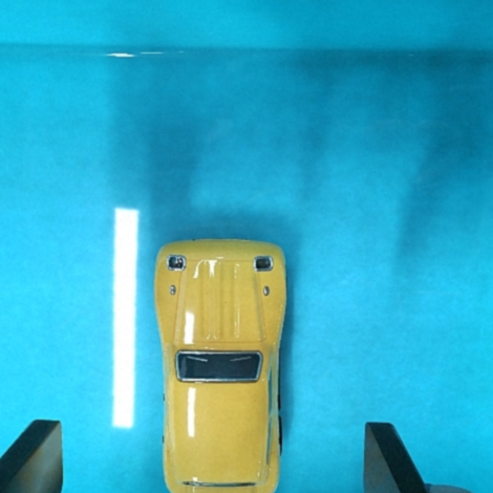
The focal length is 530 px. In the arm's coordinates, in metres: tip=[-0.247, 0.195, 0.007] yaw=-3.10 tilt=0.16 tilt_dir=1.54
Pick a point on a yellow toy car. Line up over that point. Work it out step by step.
Yellow toy car: at (211, 301)
Going straight down, the gripper lands at: (222, 399)
Error right in the picture ≈ -0.005 m
Error up in the picture ≈ 0.030 m
Picture right, in the arm's axes = (cos(yaw), sin(yaw)) = (cos(-3.10), sin(-3.10)) = (-0.999, -0.042)
Picture up, in the arm's axes = (-sin(yaw), cos(yaw)) = (0.042, -0.999)
Move = error right * picture right + error up * picture up = -0.005 * (-0.999, -0.042) + 0.030 * (0.042, -0.999) = (0.006, -0.030) m
Target = tip + move = (-0.247, 0.195) + (0.006, -0.030) = (-0.241, 0.165) m
Length of the move = sqrt(0.006^2 + (-0.030)^2) = 0.031 m
Lined up to begin with (within 0.02 m)? 0.031 >= 0.02, so no
